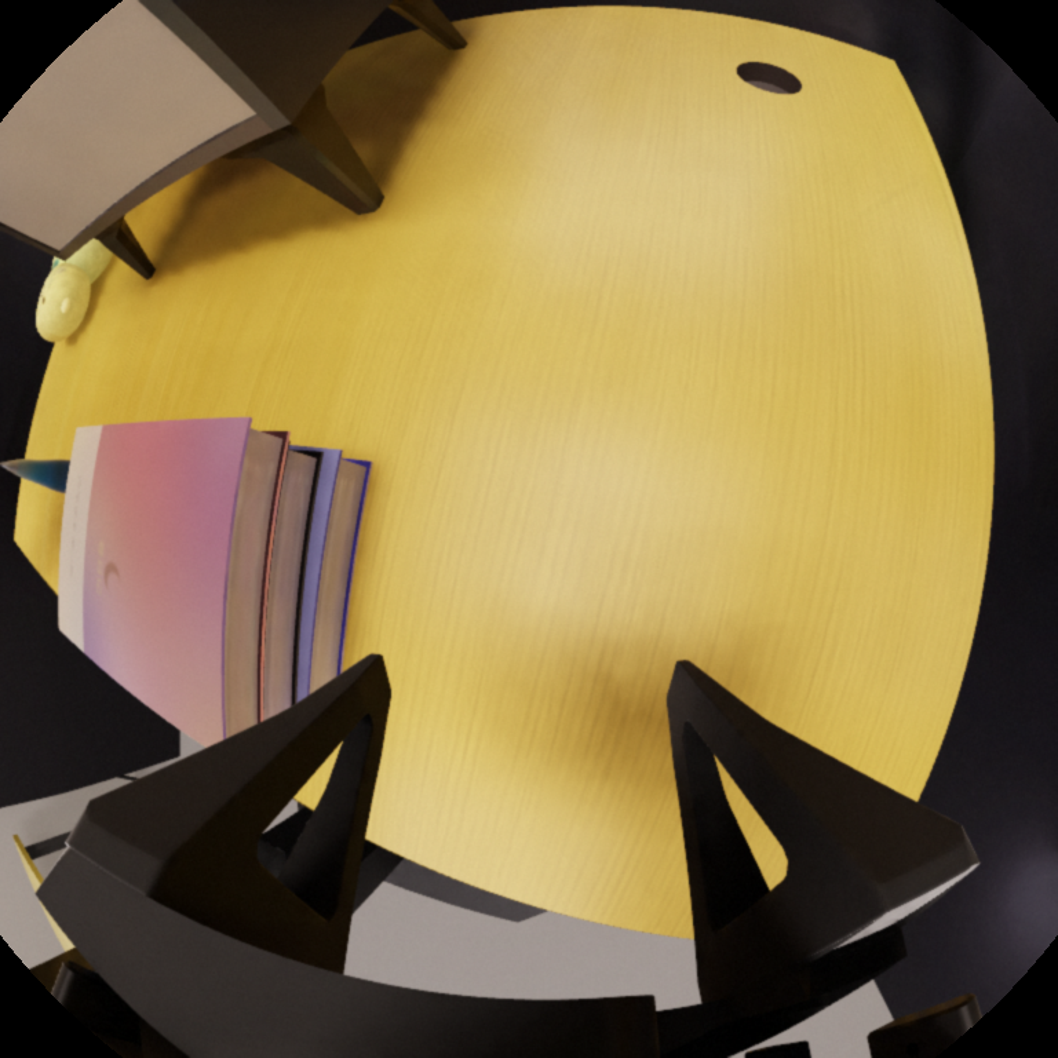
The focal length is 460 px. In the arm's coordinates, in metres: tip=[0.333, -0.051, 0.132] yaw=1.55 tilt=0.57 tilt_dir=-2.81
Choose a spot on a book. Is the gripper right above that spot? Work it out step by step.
Book: pixel (153, 584)
Spot straight below the gripper: (585, 617)
Offset right in the image ≈ -0.209 m
Offset up in the image ≈ 0.008 m
Image right, in the arm's axes = (cos(yaw), sin(yaw)) = (cos(1.55), sin(1.55)) = (0.021, 1.000)
Image up, in the arm's axes = (-sin(yaw), cos(yaw)) = (-1.000, 0.021)
Move = offset right × image right + offset up × image up = -0.209 × (0.021, 1.000) + 0.008 × (-1.000, 0.021) = (-0.012, -0.209) m
Target = tip + move = (0.333, -0.051) + (-0.012, -0.209) = (0.321, -0.260) m
Length of the move = √((-0.012)² + (-0.209)²) = 0.209 m
Lined up (within 0.02 m)? 0.209 ≥ 0.02, so no
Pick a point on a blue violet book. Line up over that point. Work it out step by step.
Blue violet book: pixel (323, 661)
Spot straight below the gripper: (585, 617)
Offset right in the image ≈ -0.145 m
Offset up in the image ≈ -0.035 m
Image right, in the arm's axes = (cos(yaw), sin(yaw)) = (cos(1.55), sin(1.55)) = (0.021, 1.000)
Image up, in the arm's axes = (-sin(yaw), cos(yaw)) = (-1.000, 0.021)
Move = offset right × image right + offset up × image up = -0.145 × (0.021, 1.000) + (-0.035) × (-1.000, 0.021) = (0.032, -0.146) m
Target = tip + move = (0.333, -0.051) + (0.032, -0.146) = (0.365, -0.197) m
Length of the move = √(0.032² + (-0.146)²) = 0.149 m
Lined up before moving (within 0.02 m)? 0.149 ≥ 0.02, so no
